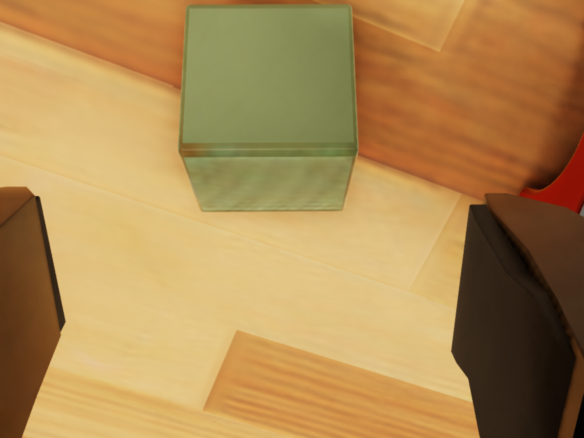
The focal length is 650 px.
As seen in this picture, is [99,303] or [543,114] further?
[99,303]

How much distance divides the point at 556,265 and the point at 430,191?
0.104 metres

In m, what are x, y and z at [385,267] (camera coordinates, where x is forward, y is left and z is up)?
(0.174, -0.025, -0.013)

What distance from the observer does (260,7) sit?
11.3 centimetres

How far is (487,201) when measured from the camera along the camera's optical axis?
78 millimetres

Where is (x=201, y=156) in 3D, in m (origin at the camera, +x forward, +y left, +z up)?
(0.105, 0.015, 0.010)

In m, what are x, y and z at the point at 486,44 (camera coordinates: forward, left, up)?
(0.148, -0.044, 0.040)

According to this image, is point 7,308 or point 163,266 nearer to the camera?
point 7,308

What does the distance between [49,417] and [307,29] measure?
5.75 inches

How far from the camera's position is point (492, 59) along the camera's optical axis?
0.149 meters

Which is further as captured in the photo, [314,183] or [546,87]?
[546,87]

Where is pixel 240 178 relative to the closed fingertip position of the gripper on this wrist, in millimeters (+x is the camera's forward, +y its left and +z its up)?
(29, 5, 13)

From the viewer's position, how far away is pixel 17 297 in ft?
0.230

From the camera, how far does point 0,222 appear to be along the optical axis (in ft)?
0.220

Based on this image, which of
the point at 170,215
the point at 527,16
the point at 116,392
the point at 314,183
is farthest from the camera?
the point at 116,392

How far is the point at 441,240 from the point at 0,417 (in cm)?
12.6

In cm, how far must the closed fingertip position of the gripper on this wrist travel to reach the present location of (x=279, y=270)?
8.9

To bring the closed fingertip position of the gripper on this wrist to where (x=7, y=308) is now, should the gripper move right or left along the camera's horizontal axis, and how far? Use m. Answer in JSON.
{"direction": "left", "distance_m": 0.025}

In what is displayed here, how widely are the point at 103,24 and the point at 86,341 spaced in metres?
0.088

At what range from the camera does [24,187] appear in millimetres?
80

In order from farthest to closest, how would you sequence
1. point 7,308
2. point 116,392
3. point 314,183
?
point 116,392, point 314,183, point 7,308

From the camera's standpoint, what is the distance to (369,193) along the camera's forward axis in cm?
16.4

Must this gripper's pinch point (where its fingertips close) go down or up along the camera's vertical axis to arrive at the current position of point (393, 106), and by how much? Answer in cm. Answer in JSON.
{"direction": "up", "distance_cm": 3.3}

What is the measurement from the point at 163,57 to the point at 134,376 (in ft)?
0.308

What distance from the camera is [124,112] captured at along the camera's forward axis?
15.4cm

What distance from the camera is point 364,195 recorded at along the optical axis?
6.47 inches

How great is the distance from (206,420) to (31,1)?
12.6 centimetres
